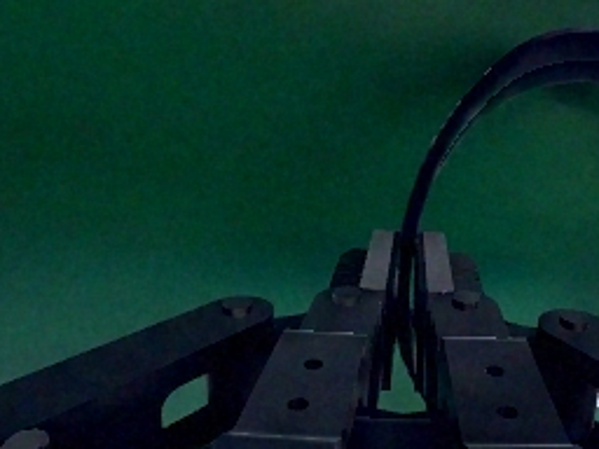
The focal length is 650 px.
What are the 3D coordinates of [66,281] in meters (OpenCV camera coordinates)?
(-0.052, 0.013, 0.163)

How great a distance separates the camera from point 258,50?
0.167 meters

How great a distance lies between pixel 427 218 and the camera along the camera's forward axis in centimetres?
20.8

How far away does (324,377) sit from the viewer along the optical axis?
0.082m

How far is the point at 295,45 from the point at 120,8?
0.043 meters

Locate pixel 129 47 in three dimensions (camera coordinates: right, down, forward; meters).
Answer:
(-0.036, -0.040, 0.154)

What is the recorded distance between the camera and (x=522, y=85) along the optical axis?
17.3cm

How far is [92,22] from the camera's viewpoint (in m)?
0.150

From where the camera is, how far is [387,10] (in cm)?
18.0

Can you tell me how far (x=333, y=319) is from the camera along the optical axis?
10.8 centimetres

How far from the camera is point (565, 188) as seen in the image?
0.235m

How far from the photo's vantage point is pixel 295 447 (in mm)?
66

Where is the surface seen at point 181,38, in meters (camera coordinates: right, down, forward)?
(-0.026, -0.044, 0.159)
